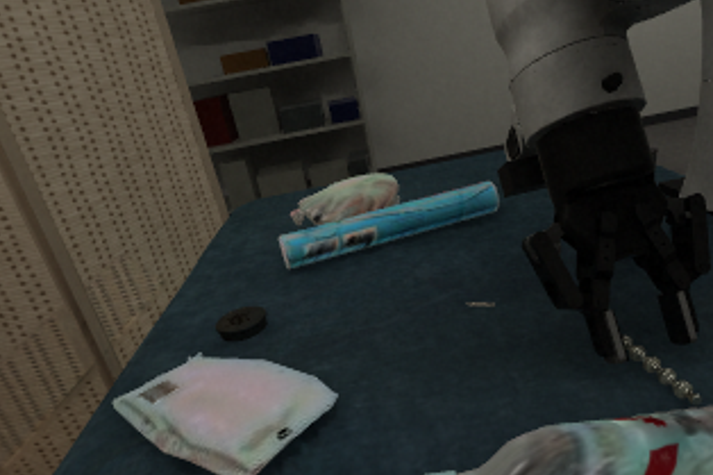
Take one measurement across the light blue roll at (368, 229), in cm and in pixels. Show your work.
Real span ≈ 30.5 cm
Endpoints: (281, 253), (499, 195)
Apparent span = √((499 - 281)² + (253 - 195)²) = 226 px
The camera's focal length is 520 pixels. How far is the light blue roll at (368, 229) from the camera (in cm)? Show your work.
Distance = focal length · real span / apparent span = 520 · 30.5 / 226 = 70.2 cm
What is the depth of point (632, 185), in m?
0.376
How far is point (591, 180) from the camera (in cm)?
35.5
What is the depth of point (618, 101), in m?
0.349
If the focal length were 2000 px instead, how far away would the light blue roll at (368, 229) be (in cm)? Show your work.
Distance = focal length · real span / apparent span = 2000 · 30.5 / 226 = 269.9 cm
